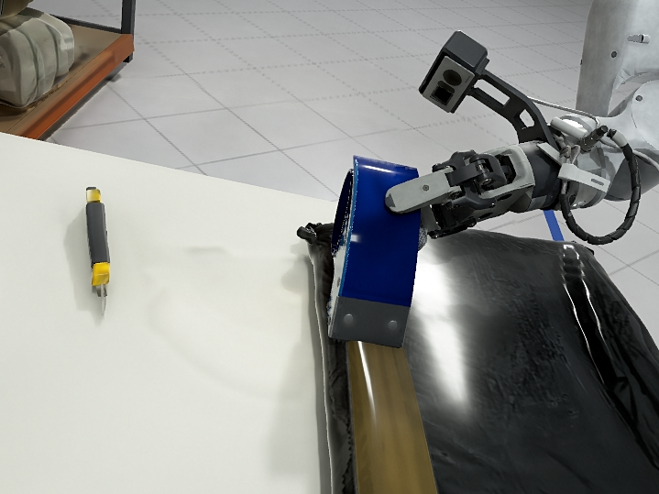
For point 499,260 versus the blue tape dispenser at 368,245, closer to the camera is the blue tape dispenser at 368,245.
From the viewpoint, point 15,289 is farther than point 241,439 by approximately 8.6cm.
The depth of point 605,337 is 56.7cm.
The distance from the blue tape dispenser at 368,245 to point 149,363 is 19.0cm.
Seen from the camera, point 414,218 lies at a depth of 53.9cm.
